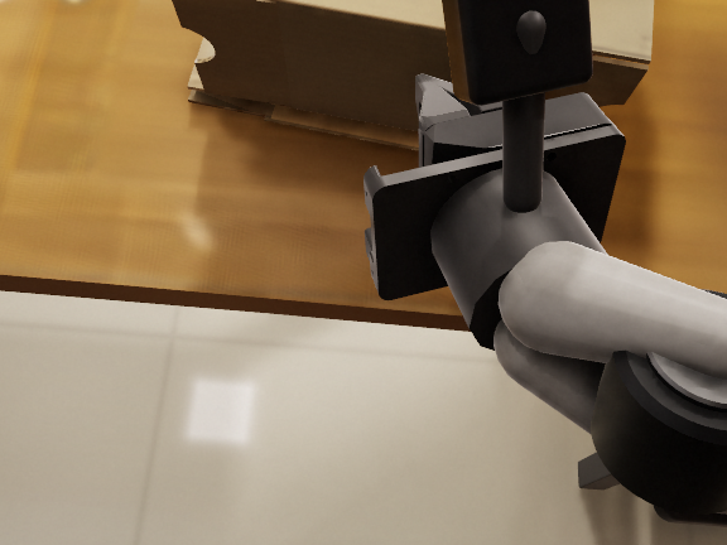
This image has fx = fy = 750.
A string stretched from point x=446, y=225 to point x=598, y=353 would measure 7.8 centimeters.
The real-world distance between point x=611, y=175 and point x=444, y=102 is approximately 7.4 centimeters.
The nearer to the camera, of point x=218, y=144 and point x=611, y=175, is point x=611, y=175.
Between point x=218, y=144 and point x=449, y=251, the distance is 22.1 centimeters.
